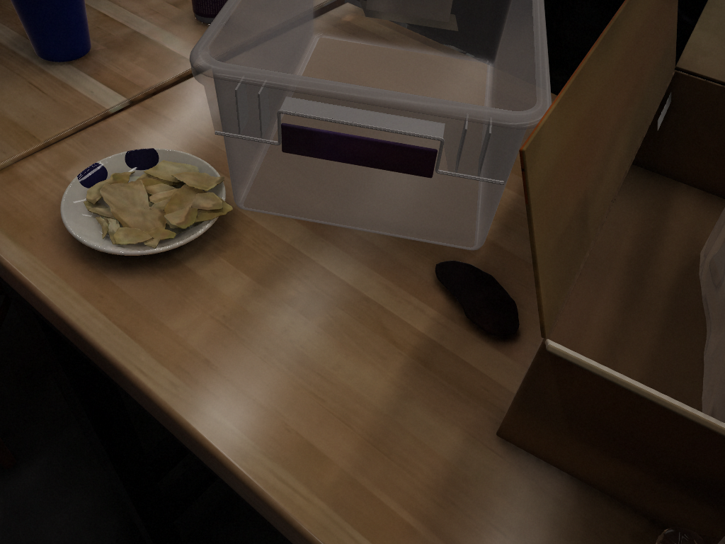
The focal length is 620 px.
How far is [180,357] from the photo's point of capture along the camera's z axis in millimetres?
470

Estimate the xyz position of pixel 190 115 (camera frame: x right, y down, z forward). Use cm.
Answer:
(-18.9, -17.1, 67.6)

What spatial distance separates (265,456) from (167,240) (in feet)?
0.705

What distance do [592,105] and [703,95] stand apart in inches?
11.59

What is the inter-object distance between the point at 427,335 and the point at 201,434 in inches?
7.50

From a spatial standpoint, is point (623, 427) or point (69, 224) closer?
point (623, 427)

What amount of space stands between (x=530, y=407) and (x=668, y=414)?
86mm

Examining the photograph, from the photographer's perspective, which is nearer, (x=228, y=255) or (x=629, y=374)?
(x=629, y=374)

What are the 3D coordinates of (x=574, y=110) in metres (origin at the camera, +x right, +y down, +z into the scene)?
(0.118, -0.090, 0.344)

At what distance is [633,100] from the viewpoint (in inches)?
18.13

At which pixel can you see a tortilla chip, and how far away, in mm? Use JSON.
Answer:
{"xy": [183, 200], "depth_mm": 543}

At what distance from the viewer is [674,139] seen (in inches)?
24.76

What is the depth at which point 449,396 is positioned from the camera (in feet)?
1.525

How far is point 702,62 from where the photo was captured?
0.586 metres

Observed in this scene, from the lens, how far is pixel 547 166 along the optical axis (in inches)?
12.58

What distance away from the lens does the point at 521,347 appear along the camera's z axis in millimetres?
500

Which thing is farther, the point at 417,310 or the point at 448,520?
the point at 417,310

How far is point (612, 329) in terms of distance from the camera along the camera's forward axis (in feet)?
1.683
